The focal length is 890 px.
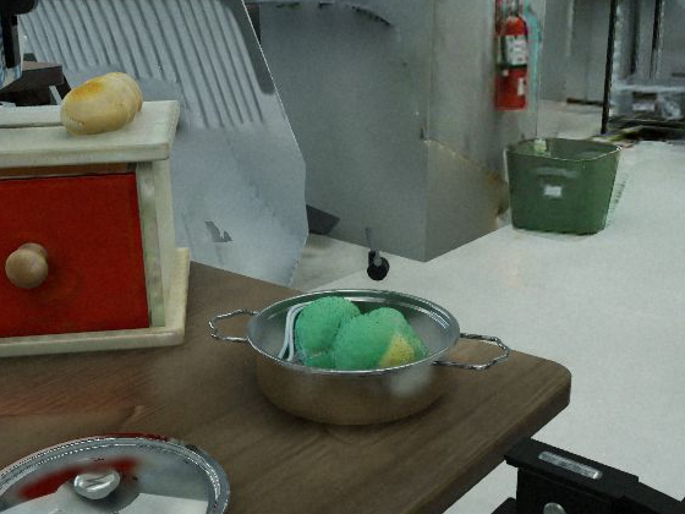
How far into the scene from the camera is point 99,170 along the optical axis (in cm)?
56.2

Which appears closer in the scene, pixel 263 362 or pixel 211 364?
pixel 263 362

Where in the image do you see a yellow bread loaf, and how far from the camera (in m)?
(82, 116), 0.454 m

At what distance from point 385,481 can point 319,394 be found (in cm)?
5.1

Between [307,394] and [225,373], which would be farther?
[225,373]

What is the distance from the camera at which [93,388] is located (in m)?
0.42

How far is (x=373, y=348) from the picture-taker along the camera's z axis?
39.2cm

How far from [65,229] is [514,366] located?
0.24 m

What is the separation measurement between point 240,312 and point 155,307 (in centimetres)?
5.2

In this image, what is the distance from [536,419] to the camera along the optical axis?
404mm

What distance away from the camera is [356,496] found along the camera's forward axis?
33.7cm

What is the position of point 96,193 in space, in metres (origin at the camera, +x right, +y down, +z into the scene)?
(-0.124, -0.032, 0.442)

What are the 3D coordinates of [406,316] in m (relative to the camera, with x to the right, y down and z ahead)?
(0.033, 0.030, 0.453)

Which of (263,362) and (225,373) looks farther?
(225,373)

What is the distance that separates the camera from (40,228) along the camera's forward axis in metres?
0.44

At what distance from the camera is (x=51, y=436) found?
0.38m

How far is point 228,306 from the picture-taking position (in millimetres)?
524

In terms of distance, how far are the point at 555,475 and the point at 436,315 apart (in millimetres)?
180
